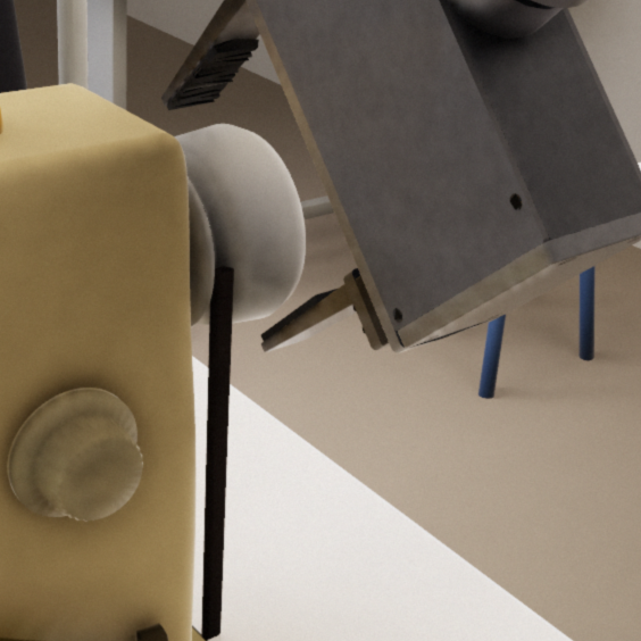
The distance from the camera to the spot at x=266, y=181 is 47.7 cm.
The distance separating the spot at x=213, y=230 and the spot at x=576, y=617 is roughly 136.4 cm.
Given the spot at x=242, y=226 and the spot at x=369, y=623, the farther one from the lens is the spot at x=369, y=623.
Between the spot at x=132, y=344 and the spot at x=576, y=617, the lens is nearest to the spot at x=132, y=344.
From the spot at x=242, y=226 to the spot at x=369, y=623 it is 21.3 cm.
The camera is separated from the spot at x=213, y=230 by 47.1 cm.
Measured from the camera, the spot at x=157, y=189 is 42.6 cm away.
